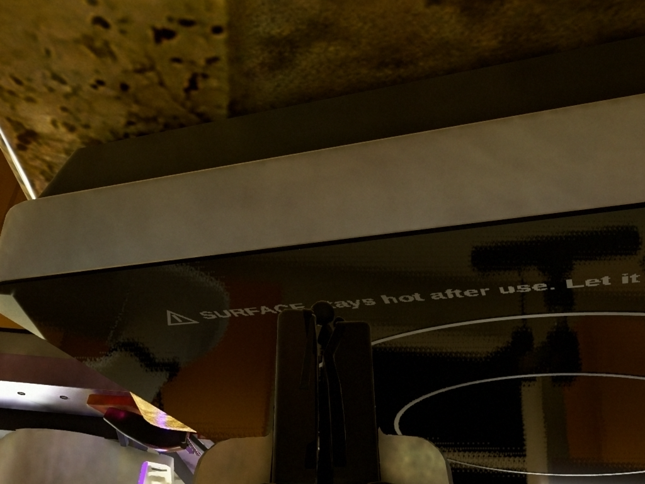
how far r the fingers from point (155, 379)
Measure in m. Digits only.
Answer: 0.117
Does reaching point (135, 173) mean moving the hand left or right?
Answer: left
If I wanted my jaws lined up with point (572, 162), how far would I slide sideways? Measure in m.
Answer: right by 0.051
